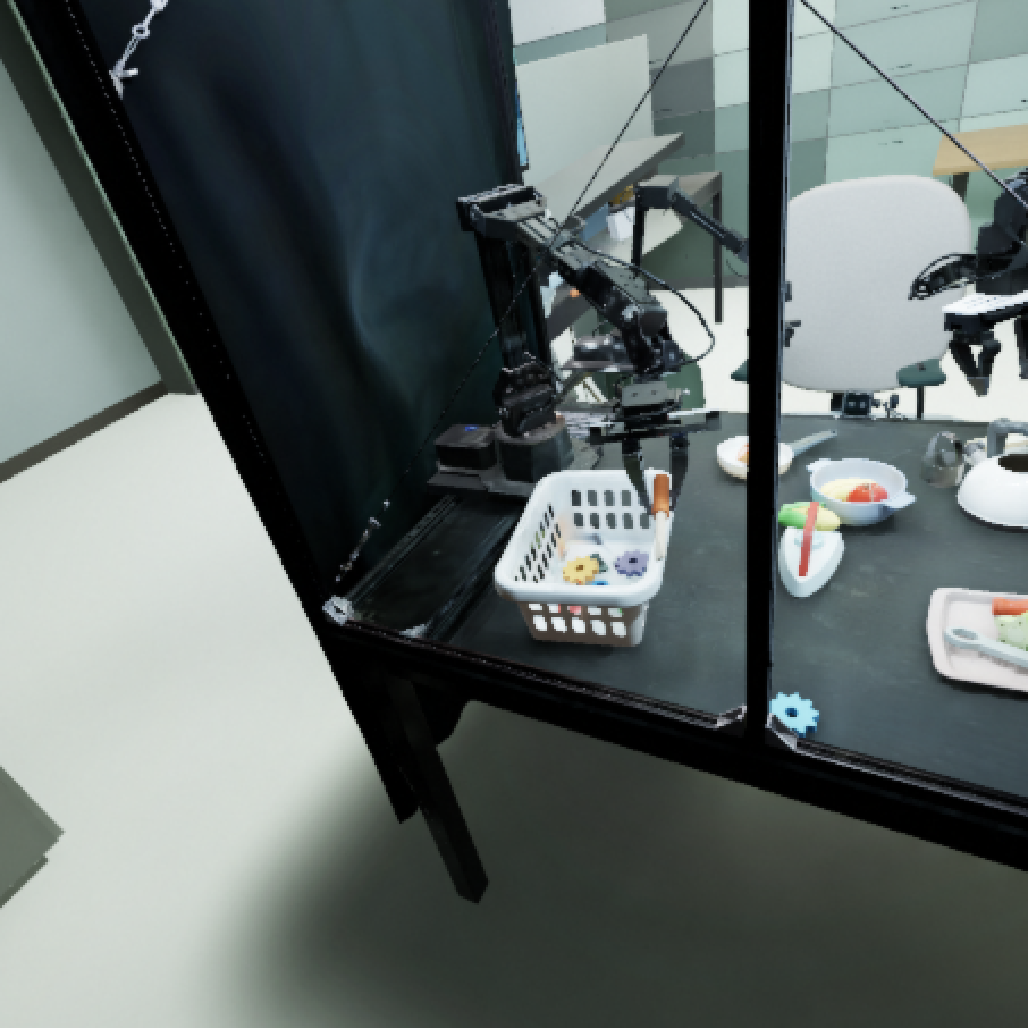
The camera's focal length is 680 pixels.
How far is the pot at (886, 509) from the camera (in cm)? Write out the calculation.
Physical span ≈ 12.9 cm
Edge pixels: (812, 492), (905, 492)
Apparent span = 905 - 812 = 93 px
Distance from the camera = focal length × physical span / apparent span = 680 × 12.9 / 93 = 94.3 cm
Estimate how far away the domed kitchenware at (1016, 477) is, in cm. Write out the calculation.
Physical span ≈ 14.2 cm
Edge pixels: (1011, 533), (1023, 422)
Apparent span = √((1023 - 1011)² + (533 - 422)²) = 112 px
Distance from the camera = focal length × physical span / apparent span = 680 × 14.2 / 112 = 86.2 cm
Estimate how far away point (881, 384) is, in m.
1.694
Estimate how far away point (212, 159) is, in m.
0.747
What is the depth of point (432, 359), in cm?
122.0
